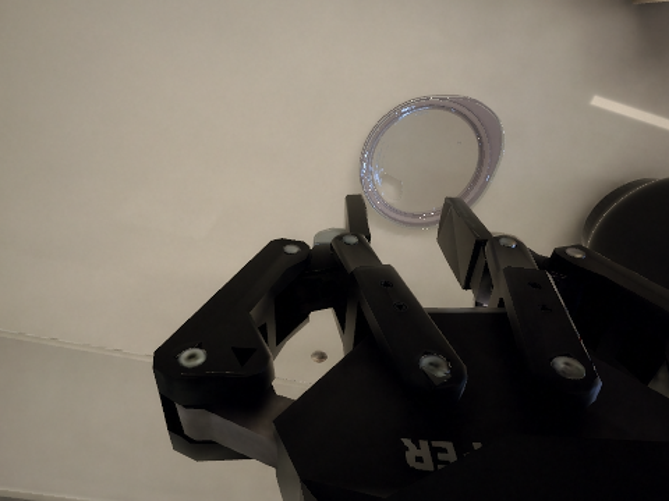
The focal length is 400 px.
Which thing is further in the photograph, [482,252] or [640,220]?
[640,220]

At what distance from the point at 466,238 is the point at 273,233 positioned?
151 mm

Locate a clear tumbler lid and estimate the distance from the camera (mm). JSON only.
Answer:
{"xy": [424, 132], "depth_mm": 230}

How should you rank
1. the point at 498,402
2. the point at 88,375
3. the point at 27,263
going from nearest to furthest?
the point at 498,402
the point at 27,263
the point at 88,375

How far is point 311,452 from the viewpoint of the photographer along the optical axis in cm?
6.9

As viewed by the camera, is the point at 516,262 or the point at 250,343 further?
the point at 516,262

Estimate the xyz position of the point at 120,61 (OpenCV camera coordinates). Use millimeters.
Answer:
(-115, -101, 213)

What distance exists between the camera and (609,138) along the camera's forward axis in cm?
24.5

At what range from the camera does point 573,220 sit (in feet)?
0.890

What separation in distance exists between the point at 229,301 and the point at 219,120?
16.5cm

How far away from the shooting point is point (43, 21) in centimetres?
20.3

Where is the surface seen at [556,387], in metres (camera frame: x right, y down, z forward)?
(0.040, 0.025, 0.074)

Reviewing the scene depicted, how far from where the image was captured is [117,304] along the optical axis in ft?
0.955

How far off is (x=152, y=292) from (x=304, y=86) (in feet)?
0.586

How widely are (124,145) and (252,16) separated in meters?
0.105

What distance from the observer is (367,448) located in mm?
70

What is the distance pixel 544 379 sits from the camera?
0.076 m

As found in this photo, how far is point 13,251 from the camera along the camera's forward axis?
10.49 inches
